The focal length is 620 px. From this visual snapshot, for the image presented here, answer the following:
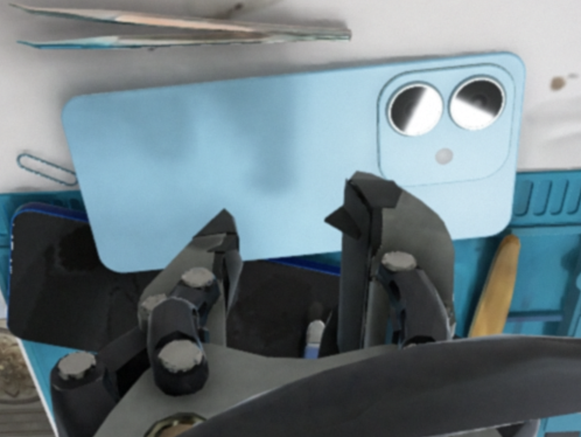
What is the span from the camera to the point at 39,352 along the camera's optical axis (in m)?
0.296

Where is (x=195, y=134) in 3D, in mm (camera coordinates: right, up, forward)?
(-34, 30, 223)

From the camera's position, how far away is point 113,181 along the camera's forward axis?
0.755 feet

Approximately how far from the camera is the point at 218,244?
0.170 m

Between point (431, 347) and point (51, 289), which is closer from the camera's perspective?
point (431, 347)

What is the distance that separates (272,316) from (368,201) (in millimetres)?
129

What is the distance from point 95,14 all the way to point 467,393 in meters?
0.191

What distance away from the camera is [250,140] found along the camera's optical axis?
8.86 inches

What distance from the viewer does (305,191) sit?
0.777ft

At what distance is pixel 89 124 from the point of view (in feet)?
0.716

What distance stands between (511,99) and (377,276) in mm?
112

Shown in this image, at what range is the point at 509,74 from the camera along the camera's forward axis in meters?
0.217

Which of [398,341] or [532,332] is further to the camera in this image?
[532,332]

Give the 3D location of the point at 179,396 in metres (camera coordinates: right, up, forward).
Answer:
(-0.020, -0.031, 0.110)

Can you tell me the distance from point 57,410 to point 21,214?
13.8 cm

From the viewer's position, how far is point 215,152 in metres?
0.227

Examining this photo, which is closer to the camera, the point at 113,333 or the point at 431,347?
the point at 431,347
